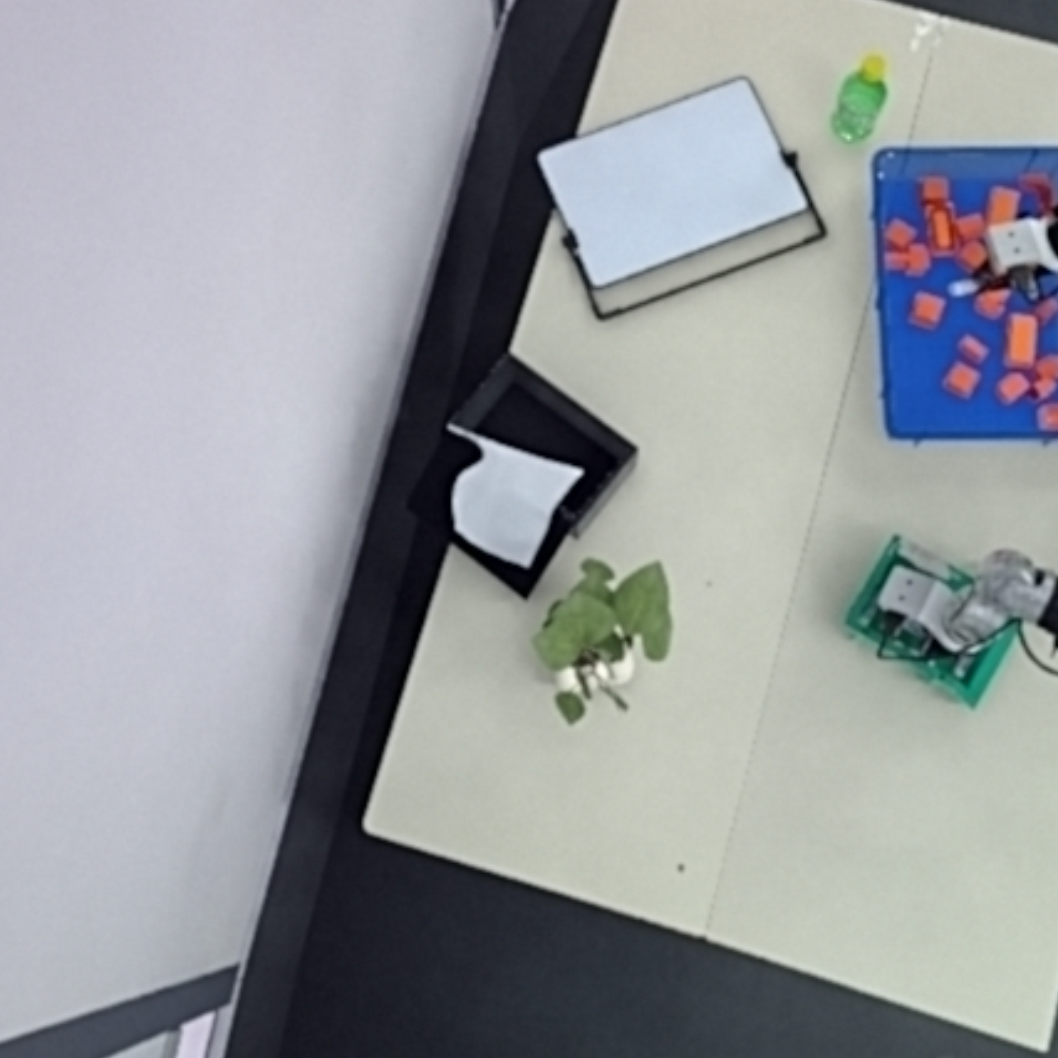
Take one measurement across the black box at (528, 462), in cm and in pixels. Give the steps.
True size: about 22.8 cm
Endpoints: (460, 551), (577, 401)
Size in the image = sqrt((577 - 460)^2 + (551 - 401)^2) = 190 px
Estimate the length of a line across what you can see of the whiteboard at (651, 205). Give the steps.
True size: about 32.3 cm
Endpoints: (560, 240), (797, 151)
Size in the image = sqrt((797 - 560)^2 + (240 - 151)^2) = 253 px
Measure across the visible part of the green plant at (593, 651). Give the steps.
True size: about 18.3 cm
Endpoints: (556, 705), (658, 560)
Size in the image = sqrt((658 - 556)^2 + (705 - 560)^2) = 177 px
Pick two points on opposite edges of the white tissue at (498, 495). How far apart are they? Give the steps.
True size: about 12.1 cm
Endpoints: (482, 547), (514, 450)
Size in the image = sqrt((514 - 482)^2 + (547 - 450)^2) = 102 px
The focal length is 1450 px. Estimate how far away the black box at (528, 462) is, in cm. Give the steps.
Distance = focal length * true size / size in the image = 1450 * 22.8 / 190 = 174.0 cm
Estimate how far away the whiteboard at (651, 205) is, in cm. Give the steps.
Distance = focal length * true size / size in the image = 1450 * 32.3 / 253 = 185.1 cm
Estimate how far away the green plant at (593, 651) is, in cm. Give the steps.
Distance = focal length * true size / size in the image = 1450 * 18.3 / 177 = 149.9 cm
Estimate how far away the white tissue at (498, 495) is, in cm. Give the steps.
Distance = focal length * true size / size in the image = 1450 * 12.1 / 102 = 172.0 cm
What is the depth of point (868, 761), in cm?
168.9
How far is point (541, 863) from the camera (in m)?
1.672
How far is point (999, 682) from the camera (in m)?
1.706
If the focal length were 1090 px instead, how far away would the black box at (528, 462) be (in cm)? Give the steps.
Distance = focal length * true size / size in the image = 1090 * 22.8 / 190 = 130.8 cm
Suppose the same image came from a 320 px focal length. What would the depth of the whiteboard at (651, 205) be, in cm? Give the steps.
Distance = focal length * true size / size in the image = 320 * 32.3 / 253 = 40.9 cm
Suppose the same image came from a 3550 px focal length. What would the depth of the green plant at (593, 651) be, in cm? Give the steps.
Distance = focal length * true size / size in the image = 3550 * 18.3 / 177 = 367.0 cm
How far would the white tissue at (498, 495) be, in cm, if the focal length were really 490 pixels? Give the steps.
Distance = focal length * true size / size in the image = 490 * 12.1 / 102 = 58.1 cm
